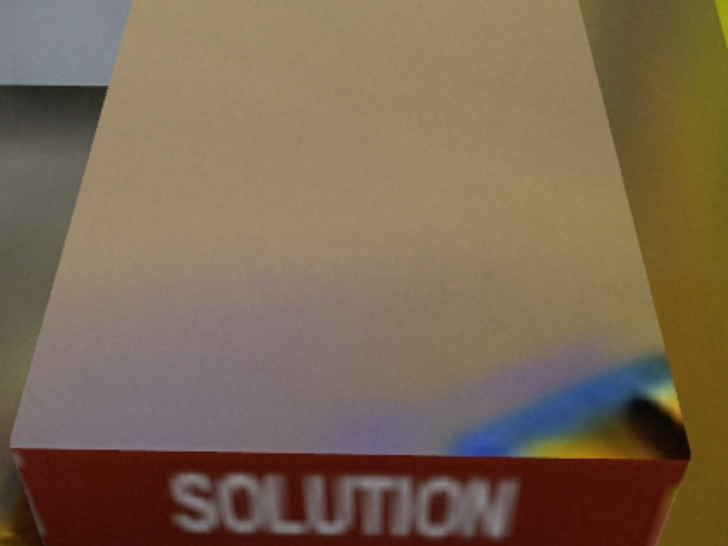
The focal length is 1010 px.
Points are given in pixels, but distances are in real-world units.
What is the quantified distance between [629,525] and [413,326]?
2.4cm

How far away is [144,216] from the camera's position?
9.5 centimetres

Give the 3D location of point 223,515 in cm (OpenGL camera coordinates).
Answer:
(-1.2, -2.0, -8.4)

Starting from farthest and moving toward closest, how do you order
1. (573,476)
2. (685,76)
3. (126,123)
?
(685,76), (126,123), (573,476)

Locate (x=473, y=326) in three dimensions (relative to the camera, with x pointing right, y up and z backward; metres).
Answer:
(0.009, -0.005, -0.086)

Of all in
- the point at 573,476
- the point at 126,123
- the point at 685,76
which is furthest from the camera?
the point at 685,76

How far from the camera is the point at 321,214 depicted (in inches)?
3.73

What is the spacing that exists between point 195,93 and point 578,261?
4.5 centimetres

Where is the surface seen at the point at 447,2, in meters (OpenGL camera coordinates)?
(0.010, 0.032, -0.118)

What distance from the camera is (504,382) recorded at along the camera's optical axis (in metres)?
0.08

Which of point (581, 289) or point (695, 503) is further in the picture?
point (695, 503)

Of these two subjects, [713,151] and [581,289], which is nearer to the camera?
[581,289]

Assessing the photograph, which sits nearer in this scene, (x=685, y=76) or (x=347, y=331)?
(x=347, y=331)

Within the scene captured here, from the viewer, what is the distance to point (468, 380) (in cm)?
8.2

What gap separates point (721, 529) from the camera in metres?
0.11

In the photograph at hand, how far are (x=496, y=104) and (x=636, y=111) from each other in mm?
69

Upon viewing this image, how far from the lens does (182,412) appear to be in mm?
80

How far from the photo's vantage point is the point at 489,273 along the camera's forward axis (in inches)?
3.53

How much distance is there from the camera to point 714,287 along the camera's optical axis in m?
0.12

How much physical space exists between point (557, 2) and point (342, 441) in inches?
2.53

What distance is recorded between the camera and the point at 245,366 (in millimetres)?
83

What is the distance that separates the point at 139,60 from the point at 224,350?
43 mm

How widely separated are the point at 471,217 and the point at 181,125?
0.03 meters
